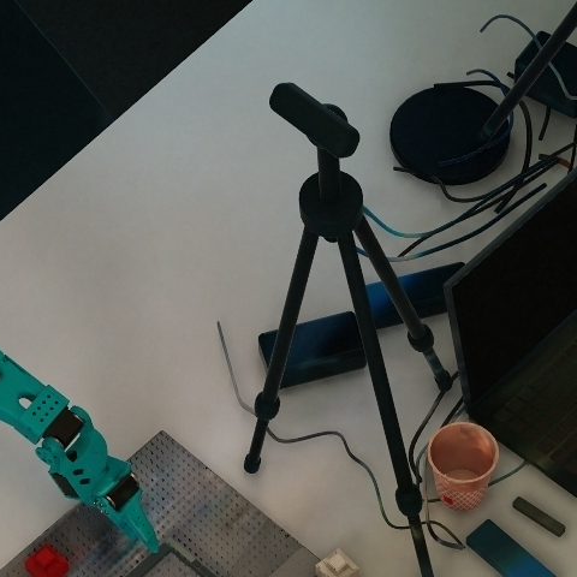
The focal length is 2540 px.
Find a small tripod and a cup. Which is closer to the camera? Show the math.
Small tripod: pixel (337, 196), depth ~ 231.0 cm
Cup: pixel (460, 489), depth ~ 260.9 cm
Comparison: 231.0 < 260.9
Answer: small tripod
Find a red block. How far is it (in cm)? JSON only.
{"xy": [41, 560], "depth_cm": 261.4}
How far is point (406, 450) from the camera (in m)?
2.706
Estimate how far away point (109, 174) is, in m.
2.950
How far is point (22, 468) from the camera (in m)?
2.721
